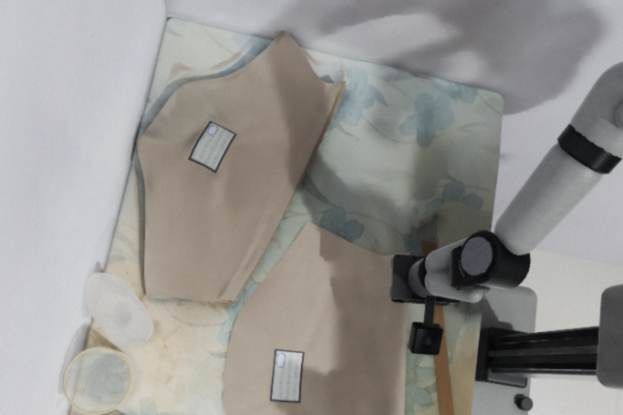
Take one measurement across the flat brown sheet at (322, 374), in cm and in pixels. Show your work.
Physical size ≈ 29.1 cm
Opposite edges: (224, 371), (404, 377)
Size in the image = √((404 - 224)² + (377 - 371)²) = 180 px
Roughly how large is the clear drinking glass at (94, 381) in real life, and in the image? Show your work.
Physical size ≈ 10.2 cm
Opposite edges: (67, 399), (132, 358)
Size in the image = √((132 - 67)² + (399 - 358)²) = 77 px
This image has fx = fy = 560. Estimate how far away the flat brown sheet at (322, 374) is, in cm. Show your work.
Distance = focal length · physical size / size in the image = 560 · 29.1 / 180 = 90.5 cm
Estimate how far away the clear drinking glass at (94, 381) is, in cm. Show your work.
Distance = focal length · physical size / size in the image = 560 · 10.2 / 77 = 74.2 cm
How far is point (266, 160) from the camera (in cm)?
91.0
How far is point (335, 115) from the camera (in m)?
0.99
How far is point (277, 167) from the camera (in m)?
0.91
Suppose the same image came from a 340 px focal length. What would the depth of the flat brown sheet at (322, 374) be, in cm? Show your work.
Distance = focal length · physical size / size in the image = 340 · 29.1 / 180 = 55.0 cm
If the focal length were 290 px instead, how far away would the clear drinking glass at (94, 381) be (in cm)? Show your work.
Distance = focal length · physical size / size in the image = 290 · 10.2 / 77 = 38.4 cm
